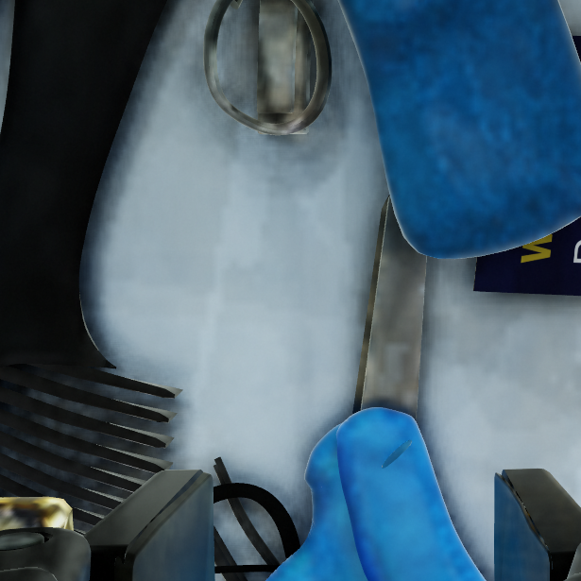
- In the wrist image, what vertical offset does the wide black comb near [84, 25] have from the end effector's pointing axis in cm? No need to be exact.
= 8 up
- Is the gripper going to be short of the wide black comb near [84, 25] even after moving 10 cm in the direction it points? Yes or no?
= No
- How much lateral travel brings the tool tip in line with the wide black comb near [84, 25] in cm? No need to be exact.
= 5 to the left
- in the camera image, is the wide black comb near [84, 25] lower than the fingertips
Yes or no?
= No
